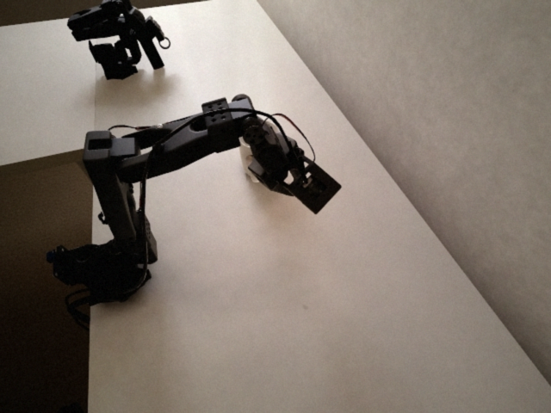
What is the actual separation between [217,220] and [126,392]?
0.959 ft

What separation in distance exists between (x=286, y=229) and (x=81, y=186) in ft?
4.823

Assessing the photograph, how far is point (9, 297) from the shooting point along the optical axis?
1.218m

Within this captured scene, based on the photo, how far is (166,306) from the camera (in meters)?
0.467

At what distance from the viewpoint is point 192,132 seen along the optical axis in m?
0.314

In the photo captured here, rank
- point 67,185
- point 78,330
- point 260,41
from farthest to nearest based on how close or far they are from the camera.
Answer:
point 67,185
point 78,330
point 260,41

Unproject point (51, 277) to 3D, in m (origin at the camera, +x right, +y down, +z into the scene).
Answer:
(-0.964, 0.305, 1.269)

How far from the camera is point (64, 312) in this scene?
1.182 m

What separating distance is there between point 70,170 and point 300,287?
167.7cm

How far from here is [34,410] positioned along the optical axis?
39.08 inches

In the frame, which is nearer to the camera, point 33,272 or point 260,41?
point 260,41

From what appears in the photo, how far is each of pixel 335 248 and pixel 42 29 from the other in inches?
49.01

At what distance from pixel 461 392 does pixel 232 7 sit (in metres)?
1.332

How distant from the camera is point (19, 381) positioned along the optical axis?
104.2cm

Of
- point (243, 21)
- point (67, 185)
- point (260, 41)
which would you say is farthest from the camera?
point (67, 185)

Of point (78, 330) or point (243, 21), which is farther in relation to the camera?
point (78, 330)

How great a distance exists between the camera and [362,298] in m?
0.476

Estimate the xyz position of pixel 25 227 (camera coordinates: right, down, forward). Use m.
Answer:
(-1.199, 0.101, 1.416)

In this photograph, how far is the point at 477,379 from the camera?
411 mm

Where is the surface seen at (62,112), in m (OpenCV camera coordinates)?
(-0.544, -0.241, 0.754)

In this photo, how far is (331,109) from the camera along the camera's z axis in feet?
2.515

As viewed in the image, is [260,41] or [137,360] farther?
[260,41]
